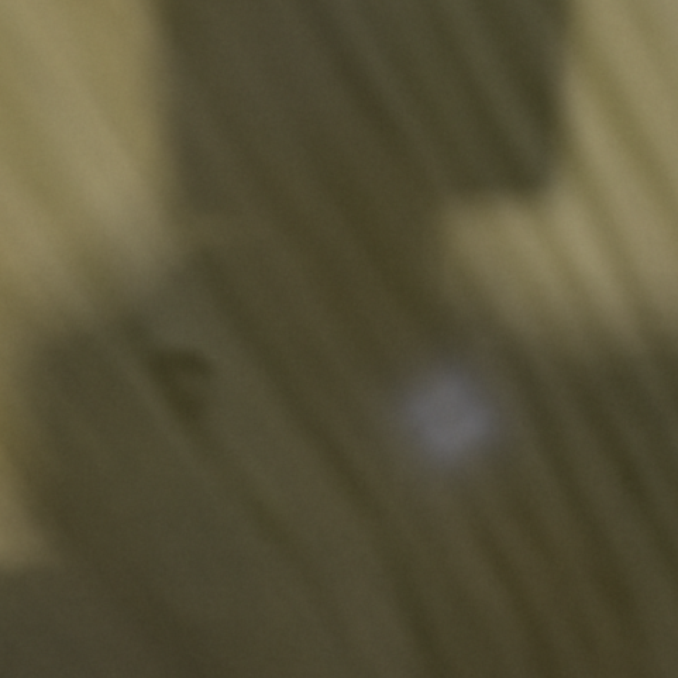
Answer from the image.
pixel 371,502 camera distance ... 0.101m
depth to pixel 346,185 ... 0.095m
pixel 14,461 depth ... 0.104m
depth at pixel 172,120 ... 0.096m
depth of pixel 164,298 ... 0.099m
